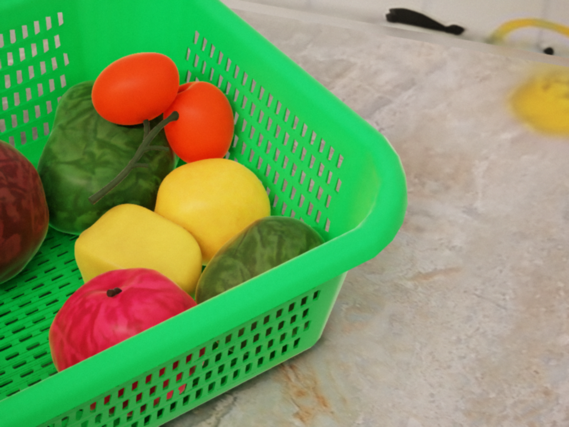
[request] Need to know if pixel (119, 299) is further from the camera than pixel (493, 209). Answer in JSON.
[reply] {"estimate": false}
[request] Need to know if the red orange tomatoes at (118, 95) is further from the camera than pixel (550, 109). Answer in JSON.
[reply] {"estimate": false}
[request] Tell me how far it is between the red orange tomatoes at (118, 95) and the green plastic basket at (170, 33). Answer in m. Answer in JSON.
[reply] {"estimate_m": 0.08}
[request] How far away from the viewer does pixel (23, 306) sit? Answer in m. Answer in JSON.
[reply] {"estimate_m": 0.88}
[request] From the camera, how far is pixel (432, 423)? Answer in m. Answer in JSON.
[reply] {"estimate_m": 0.84}
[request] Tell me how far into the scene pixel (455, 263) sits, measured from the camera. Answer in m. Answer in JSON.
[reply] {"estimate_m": 0.93}
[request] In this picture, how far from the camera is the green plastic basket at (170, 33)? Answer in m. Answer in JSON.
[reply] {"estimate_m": 0.94}
